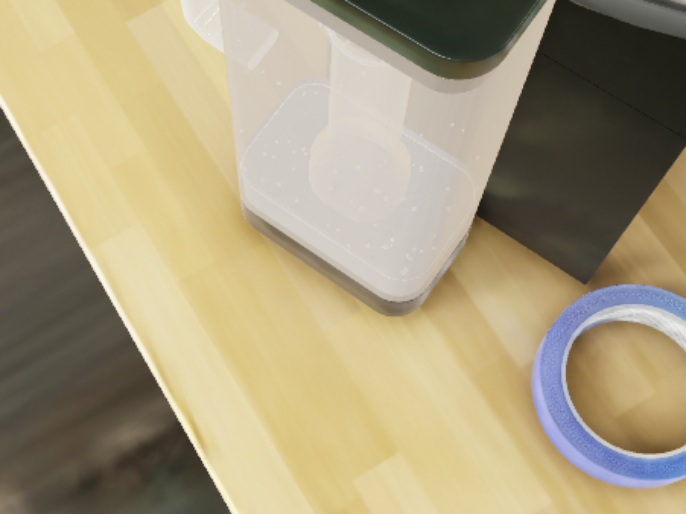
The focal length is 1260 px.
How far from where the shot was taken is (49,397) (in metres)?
1.43

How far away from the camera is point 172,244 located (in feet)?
2.35

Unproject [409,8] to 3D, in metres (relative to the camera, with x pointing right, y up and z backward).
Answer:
(0.022, 0.083, -0.419)

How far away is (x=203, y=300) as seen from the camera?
70.6cm

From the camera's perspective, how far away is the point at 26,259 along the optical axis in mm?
1481

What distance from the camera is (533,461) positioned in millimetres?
685

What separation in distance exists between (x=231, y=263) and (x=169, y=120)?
3.85 inches

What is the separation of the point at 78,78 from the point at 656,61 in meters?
0.38

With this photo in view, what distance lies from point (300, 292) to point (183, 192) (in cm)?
9.1

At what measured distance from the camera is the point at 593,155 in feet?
1.93

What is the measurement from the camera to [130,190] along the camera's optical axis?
72.5cm

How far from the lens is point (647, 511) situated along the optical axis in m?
0.68

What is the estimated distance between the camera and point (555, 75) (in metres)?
0.55

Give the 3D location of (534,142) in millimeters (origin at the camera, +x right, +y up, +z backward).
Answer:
(90, 55, -610)

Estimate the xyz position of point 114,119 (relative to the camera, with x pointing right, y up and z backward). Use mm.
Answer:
(-136, 82, -740)
